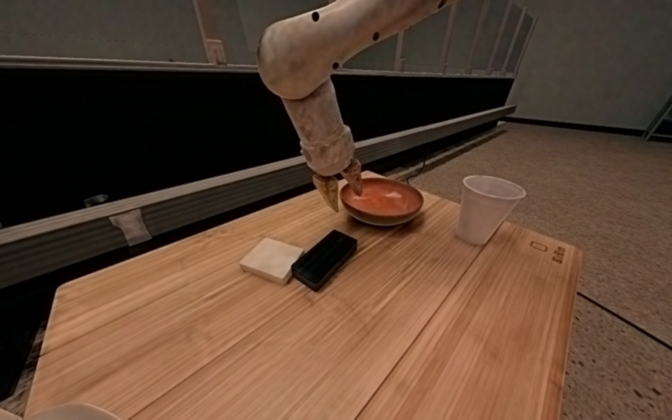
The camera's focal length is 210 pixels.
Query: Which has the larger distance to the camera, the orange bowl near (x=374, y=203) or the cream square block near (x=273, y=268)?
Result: orange bowl
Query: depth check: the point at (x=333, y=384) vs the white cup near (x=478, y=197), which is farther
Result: white cup near (x=478, y=197)
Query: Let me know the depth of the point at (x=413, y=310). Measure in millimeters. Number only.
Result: 321
